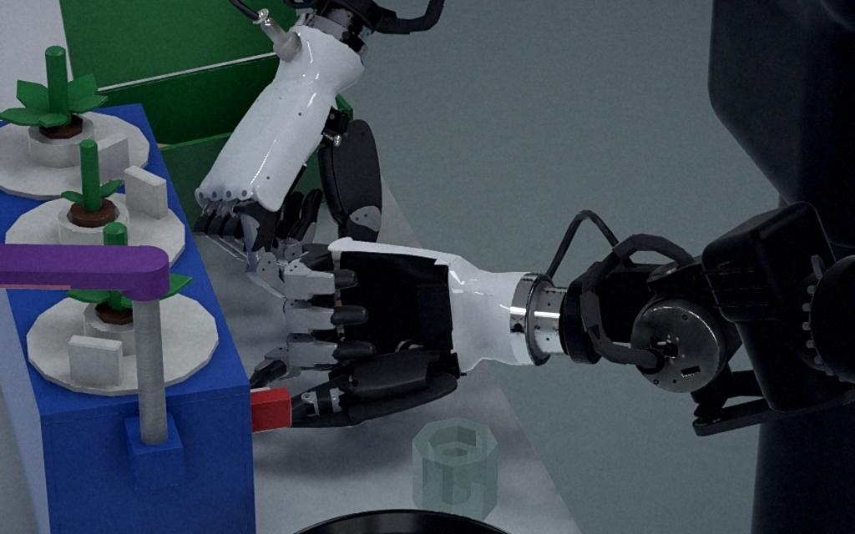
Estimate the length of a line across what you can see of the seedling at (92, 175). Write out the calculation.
Physical size ≈ 5.0 cm
Opposite edges: (85, 227), (97, 143)
Size in pixels = √((97 − 85)² + (227 − 143)²) = 85 px
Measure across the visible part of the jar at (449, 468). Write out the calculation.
Physical size ≈ 4.9 cm
Opposite edges: (412, 468), (497, 469)
Size in pixels = √((497 − 412)² + (469 − 468)²) = 85 px
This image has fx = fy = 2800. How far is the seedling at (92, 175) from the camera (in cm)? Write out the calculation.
Distance = focal length × physical size / size in pixels = 2800 × 5.0 / 85 = 164.7 cm
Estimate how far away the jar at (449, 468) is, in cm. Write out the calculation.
Distance = focal length × physical size / size in pixels = 2800 × 4.9 / 85 = 161.4 cm
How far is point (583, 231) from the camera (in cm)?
332.3
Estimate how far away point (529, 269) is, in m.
3.25
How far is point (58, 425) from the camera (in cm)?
149.0
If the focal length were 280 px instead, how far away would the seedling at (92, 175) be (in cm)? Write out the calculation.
Distance = focal length × physical size / size in pixels = 280 × 5.0 / 85 = 16.5 cm
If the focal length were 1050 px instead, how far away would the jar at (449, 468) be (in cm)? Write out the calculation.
Distance = focal length × physical size / size in pixels = 1050 × 4.9 / 85 = 60.5 cm
